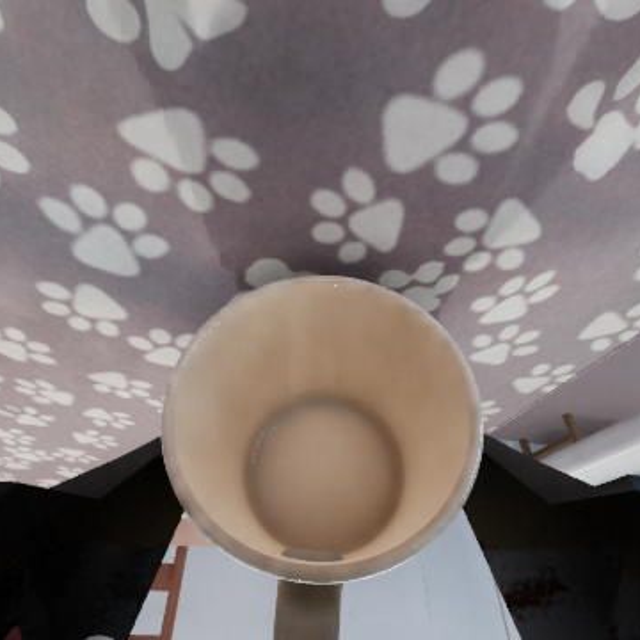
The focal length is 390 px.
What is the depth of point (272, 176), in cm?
11.0
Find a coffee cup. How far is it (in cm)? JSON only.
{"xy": [306, 390], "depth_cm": 17.1}
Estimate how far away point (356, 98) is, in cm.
9.4
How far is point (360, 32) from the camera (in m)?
0.085
